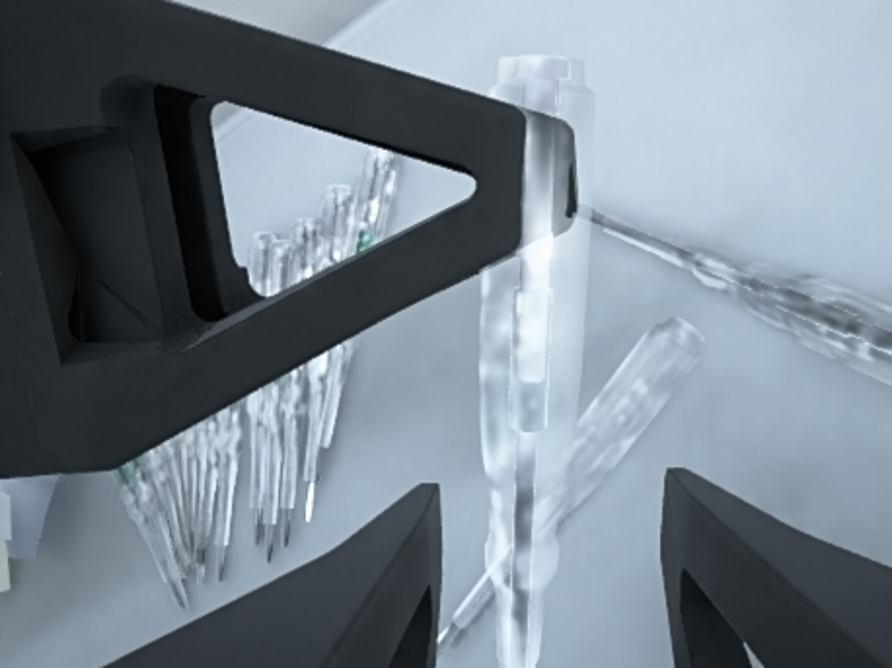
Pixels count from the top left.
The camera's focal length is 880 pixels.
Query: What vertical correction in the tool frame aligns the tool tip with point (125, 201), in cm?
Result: 4.2 cm up
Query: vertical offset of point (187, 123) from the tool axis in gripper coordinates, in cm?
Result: 4.8 cm up
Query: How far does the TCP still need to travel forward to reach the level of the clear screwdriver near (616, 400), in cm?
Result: 13.1 cm
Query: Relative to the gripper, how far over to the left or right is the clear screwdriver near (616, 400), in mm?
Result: 25 mm right
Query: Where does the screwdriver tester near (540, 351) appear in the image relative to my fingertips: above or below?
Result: above
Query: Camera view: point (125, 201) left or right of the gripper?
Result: left
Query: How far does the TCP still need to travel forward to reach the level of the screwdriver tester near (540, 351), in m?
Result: 0.016 m
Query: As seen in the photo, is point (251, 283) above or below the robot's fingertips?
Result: above
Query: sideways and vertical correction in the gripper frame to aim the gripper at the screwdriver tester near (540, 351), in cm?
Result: 0.1 cm left, then 1.8 cm up
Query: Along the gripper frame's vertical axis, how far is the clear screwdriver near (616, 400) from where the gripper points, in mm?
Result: 51 mm down
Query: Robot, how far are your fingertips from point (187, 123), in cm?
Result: 8.3 cm
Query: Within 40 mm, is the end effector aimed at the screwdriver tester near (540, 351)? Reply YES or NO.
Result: YES
